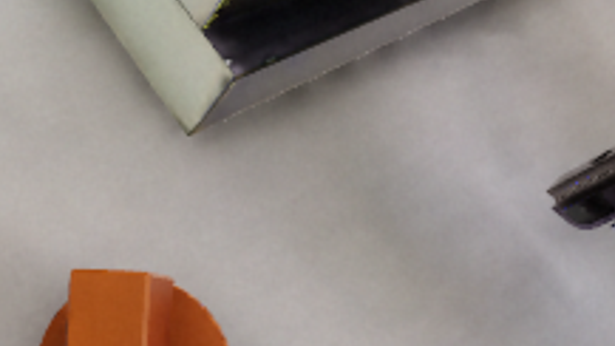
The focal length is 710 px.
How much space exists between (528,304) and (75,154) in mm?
142

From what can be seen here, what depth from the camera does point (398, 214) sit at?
8.68 inches

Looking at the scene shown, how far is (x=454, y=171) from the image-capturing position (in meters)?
0.242

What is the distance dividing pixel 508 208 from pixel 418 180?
3.4 centimetres

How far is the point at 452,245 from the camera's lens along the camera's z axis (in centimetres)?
22.6

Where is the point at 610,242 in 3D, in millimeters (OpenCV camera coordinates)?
(97, 23, 265)

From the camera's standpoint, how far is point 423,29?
27.1 centimetres

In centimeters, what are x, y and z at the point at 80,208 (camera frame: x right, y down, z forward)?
(-5.5, 0.9, 16.5)

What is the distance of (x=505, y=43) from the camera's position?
292mm

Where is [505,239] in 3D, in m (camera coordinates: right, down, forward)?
(0.059, 0.021, 0.239)

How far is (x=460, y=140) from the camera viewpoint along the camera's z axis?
251mm

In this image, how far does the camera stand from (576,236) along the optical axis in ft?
0.846

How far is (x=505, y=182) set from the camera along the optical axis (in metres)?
0.253

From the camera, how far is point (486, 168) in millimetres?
251
